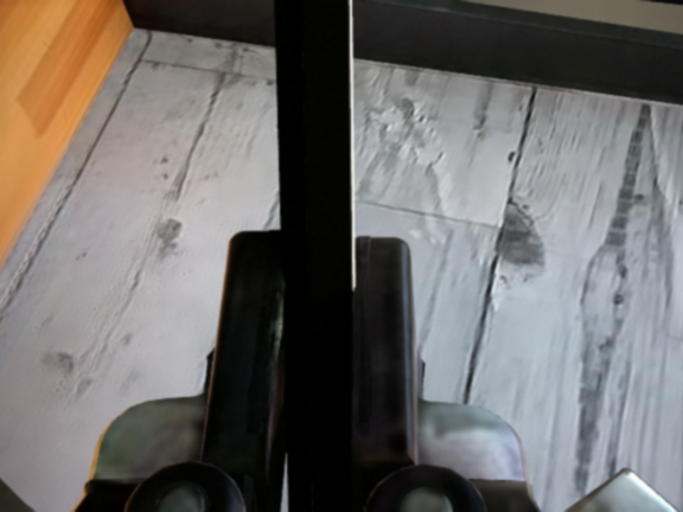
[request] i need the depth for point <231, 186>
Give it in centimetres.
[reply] 44.8
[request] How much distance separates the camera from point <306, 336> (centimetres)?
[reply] 11.6
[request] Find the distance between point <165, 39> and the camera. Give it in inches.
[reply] 20.0
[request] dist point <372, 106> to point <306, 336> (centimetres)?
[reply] 36.4
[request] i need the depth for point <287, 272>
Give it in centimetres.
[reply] 11.4
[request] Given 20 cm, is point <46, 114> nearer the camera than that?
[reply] No
